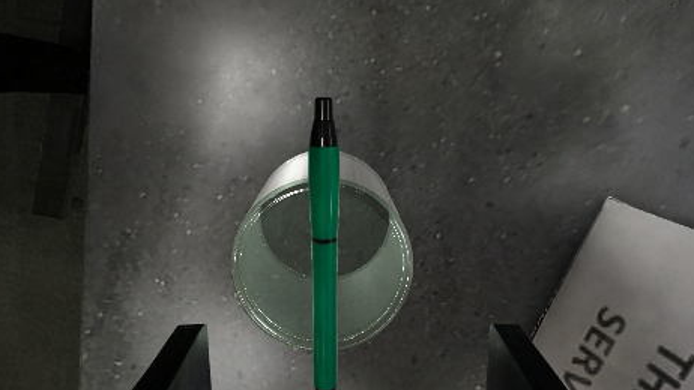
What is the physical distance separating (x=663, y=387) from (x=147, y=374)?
0.233 m

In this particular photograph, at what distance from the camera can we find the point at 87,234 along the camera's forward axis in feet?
0.921

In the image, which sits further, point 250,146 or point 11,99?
point 11,99

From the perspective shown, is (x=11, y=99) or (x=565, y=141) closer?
(x=565, y=141)

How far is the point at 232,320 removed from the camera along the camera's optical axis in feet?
0.967

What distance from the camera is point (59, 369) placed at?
4.446 feet

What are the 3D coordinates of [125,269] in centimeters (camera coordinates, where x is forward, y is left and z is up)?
(28.6, 13.5, -4.5)

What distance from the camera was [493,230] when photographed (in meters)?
0.288

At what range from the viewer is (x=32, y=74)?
2.365 ft

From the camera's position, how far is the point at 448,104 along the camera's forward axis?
0.272 metres

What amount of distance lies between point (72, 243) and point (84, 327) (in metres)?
1.150

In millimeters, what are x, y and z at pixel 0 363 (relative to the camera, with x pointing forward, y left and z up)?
(1345, 994, -485)

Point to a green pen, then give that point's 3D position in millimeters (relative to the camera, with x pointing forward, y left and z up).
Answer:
[326, 287], at (184, 8, -36)

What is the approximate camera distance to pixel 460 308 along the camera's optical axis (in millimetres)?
298

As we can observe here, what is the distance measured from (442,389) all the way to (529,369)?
0.229 metres

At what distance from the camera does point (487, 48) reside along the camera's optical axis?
0.266 m

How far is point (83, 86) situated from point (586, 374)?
36.32 inches

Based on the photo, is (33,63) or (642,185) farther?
(33,63)
